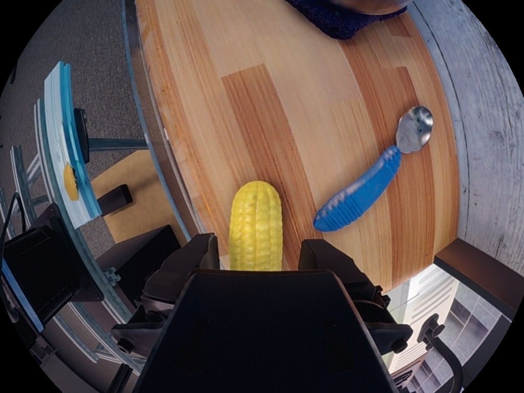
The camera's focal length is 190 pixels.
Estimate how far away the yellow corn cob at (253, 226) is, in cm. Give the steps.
Physical span ≈ 2.9 cm
Edge pixels: (229, 226), (281, 226)
Span in the image = 281 − 229 = 52 px
Distance from the camera = focal length × physical span / span in the image = 190 × 2.9 / 52 = 10.6 cm
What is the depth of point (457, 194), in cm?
12.7
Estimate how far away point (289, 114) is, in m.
0.11
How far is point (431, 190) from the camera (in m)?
0.12
